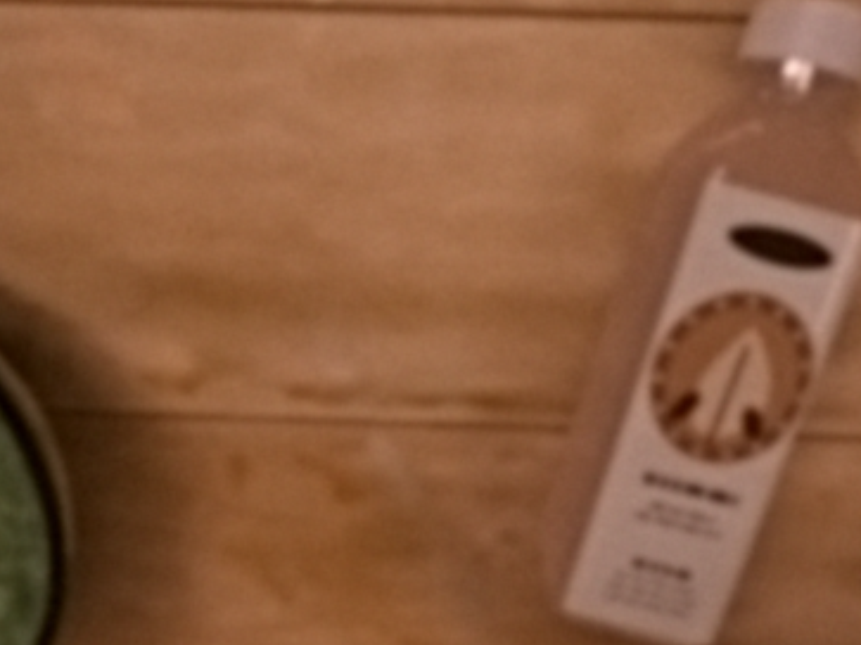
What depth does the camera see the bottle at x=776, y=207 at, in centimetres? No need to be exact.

Around 19 cm.

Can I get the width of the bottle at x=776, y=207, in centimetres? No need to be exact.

Around 7 cm.

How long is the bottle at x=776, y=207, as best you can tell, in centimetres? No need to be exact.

Around 18 cm.

